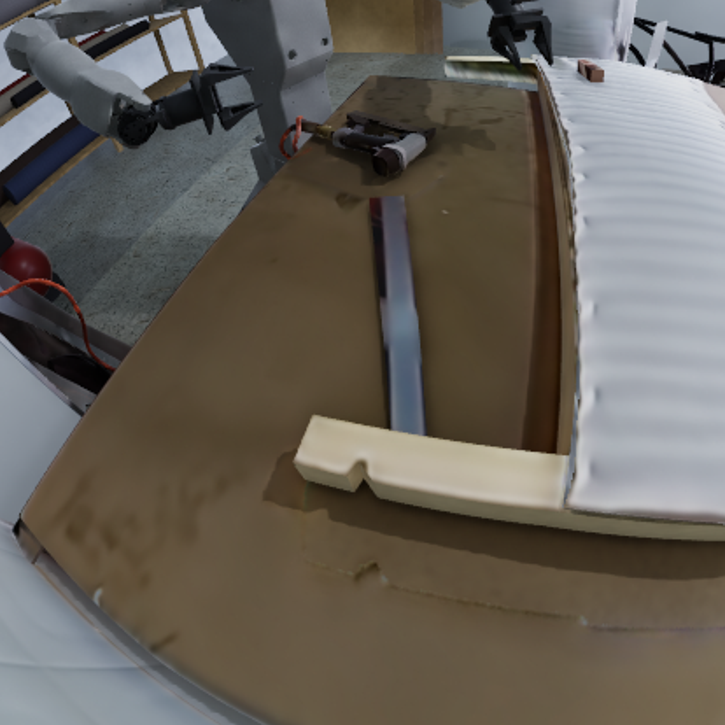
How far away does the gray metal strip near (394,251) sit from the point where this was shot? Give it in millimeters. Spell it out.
Five hundred eighty-seven millimetres

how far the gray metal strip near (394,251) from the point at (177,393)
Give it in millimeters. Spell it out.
Three hundred forty-three millimetres

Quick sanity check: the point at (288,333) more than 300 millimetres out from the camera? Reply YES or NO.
YES

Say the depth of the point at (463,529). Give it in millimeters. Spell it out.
Three hundred ninety-two millimetres

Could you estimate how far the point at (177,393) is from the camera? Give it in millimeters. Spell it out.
Five hundred seven millimetres

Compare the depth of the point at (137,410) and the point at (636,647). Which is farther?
The point at (137,410)

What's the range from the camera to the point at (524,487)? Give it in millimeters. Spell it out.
Three hundred forty-eight millimetres

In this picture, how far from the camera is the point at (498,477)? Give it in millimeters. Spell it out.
Three hundred fifty-seven millimetres

